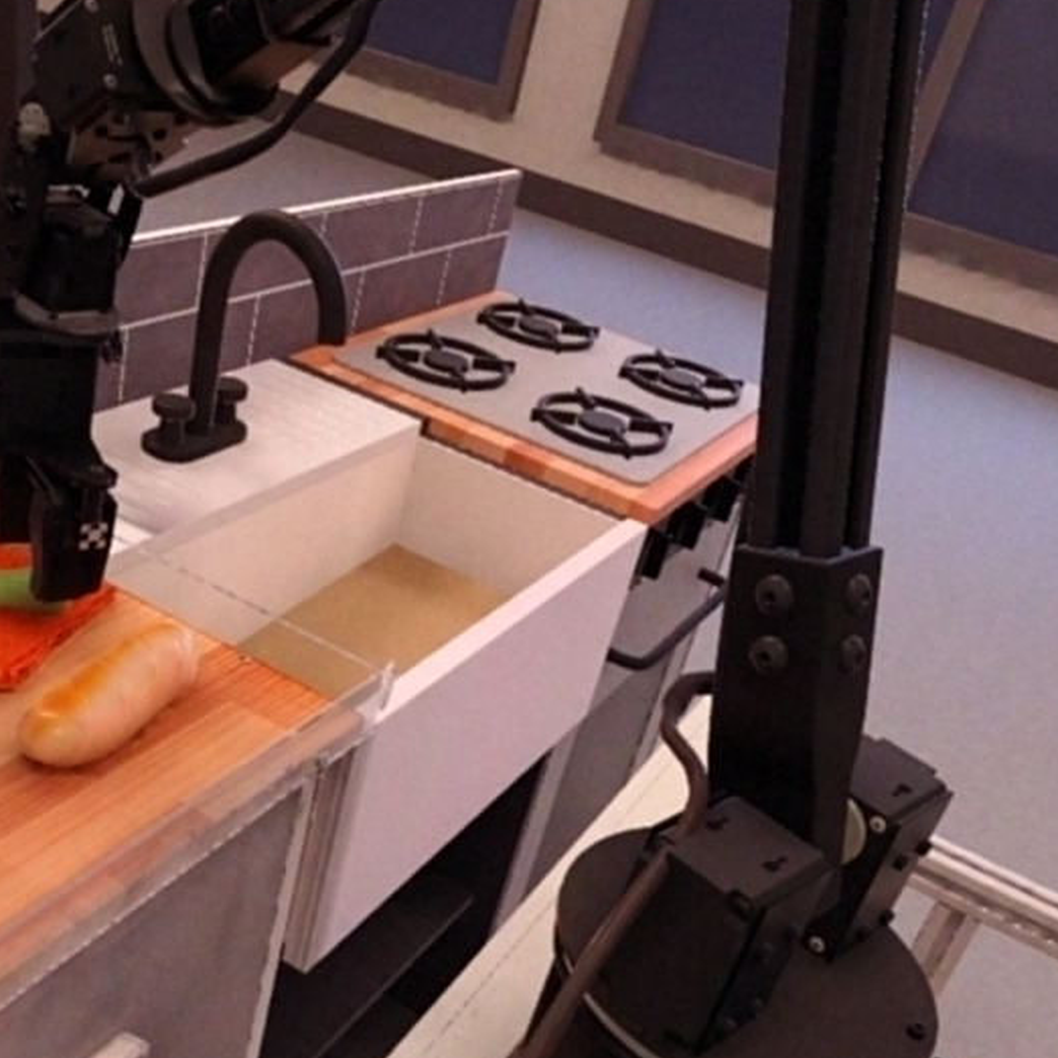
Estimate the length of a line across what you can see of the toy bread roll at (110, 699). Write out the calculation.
Real span ≈ 3.3 cm
Endpoints: (87, 664), (133, 732)
Span in pixels = √((133 − 87)² + (732 − 664)²) = 82 px
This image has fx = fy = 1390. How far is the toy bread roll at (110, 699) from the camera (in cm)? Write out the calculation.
Depth = focal length × real span ÷ span in pixels = 1390 × 3.3 ÷ 82 = 55.9 cm
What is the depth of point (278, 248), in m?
0.899
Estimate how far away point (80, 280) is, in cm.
49.6
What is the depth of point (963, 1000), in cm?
130.4
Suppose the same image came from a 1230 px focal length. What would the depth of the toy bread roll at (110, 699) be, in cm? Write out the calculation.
Depth = focal length × real span ÷ span in pixels = 1230 × 3.3 ÷ 82 = 49.5 cm
